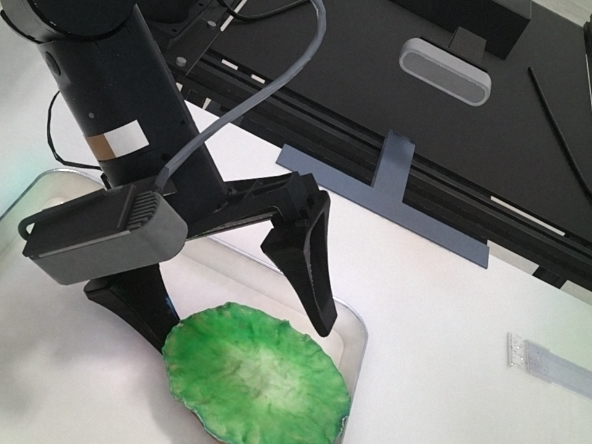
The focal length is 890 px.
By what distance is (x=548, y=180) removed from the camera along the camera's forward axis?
1.033 meters

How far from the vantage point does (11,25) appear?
1.539 feet

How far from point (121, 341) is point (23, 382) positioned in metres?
0.070

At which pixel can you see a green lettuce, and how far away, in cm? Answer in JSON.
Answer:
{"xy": [222, 357], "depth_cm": 55.0}

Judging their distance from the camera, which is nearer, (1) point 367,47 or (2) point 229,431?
(2) point 229,431

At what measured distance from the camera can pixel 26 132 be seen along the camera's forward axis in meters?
0.671

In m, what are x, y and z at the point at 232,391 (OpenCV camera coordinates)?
(-0.038, 0.102, 0.532)

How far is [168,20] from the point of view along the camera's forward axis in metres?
0.825

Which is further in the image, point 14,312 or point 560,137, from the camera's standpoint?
point 560,137

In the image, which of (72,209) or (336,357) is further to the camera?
(336,357)

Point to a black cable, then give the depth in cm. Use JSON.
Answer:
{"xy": [545, 105], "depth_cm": 117.8}

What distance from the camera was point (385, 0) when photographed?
1238mm

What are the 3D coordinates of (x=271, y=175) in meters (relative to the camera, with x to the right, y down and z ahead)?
(-0.021, -0.040, 0.759)

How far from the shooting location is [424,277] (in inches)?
29.15

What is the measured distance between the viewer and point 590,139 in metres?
1.170

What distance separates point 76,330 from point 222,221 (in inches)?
5.44

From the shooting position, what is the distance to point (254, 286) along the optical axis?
2.074 ft

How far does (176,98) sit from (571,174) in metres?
0.719

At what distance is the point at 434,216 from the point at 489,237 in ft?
0.965

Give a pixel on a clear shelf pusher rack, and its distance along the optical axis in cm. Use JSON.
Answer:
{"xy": [586, 383], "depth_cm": 71.4}
